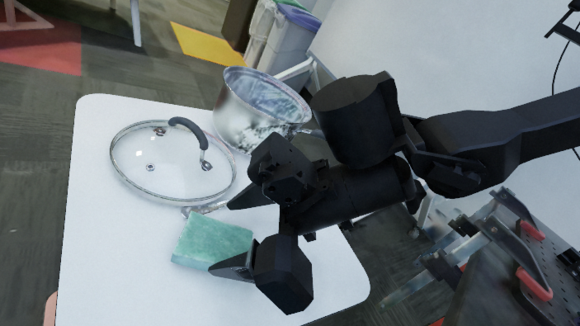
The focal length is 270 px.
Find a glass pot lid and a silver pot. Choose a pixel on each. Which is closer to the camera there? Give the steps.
Glass pot lid: pixel (205, 163), depth ~ 38.3 cm
Silver pot: pixel (236, 116), depth ~ 44.6 cm
Compare the depths: 38.3 < 44.6
Closer to the camera: glass pot lid
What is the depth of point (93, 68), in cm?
143.5
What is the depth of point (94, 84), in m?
1.345
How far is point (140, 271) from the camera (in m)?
0.266
